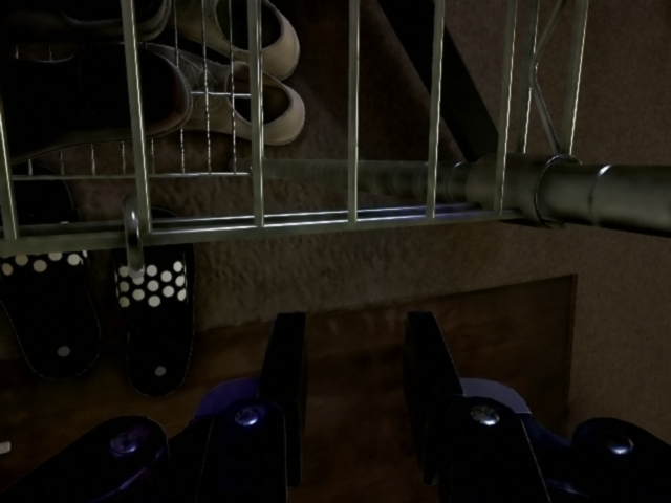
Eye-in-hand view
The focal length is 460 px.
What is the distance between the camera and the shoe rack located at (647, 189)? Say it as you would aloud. Thirteen centimetres.
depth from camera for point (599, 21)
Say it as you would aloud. Ninety-five centimetres.
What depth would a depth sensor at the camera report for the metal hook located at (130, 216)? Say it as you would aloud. Twelve centimetres.
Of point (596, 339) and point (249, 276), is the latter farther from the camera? No.
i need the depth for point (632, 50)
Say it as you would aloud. One hundred one centimetres.
